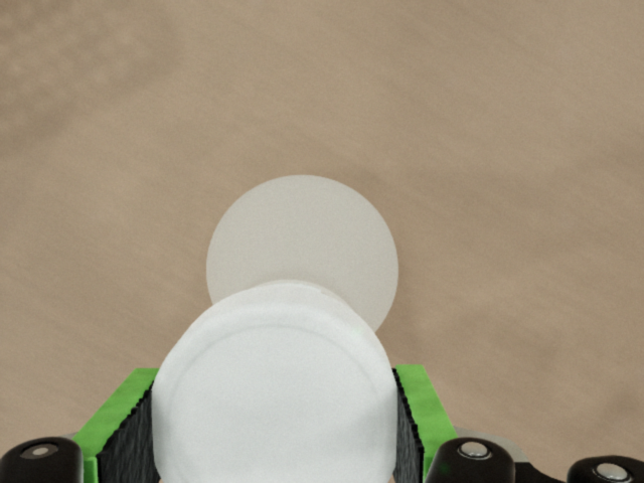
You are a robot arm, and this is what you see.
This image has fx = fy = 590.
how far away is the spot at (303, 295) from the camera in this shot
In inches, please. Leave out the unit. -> 5.0
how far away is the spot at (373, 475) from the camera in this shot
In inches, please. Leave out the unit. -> 4.9
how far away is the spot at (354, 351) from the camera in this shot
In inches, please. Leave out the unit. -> 4.7
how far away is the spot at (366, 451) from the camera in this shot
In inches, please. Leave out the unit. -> 4.9
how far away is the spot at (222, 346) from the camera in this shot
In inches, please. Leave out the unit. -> 4.7
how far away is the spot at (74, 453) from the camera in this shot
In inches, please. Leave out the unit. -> 3.5
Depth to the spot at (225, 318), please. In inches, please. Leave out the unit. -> 4.7
